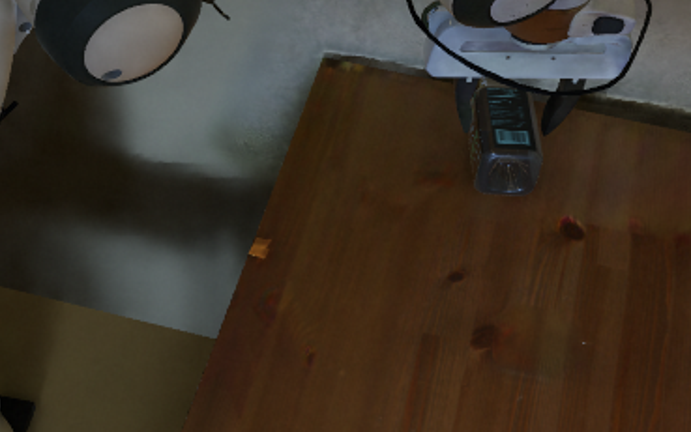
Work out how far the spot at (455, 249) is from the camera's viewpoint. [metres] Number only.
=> 1.30
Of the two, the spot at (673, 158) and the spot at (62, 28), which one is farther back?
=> spot at (673, 158)
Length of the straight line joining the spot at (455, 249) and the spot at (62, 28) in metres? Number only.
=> 0.62
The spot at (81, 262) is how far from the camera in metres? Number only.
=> 1.88
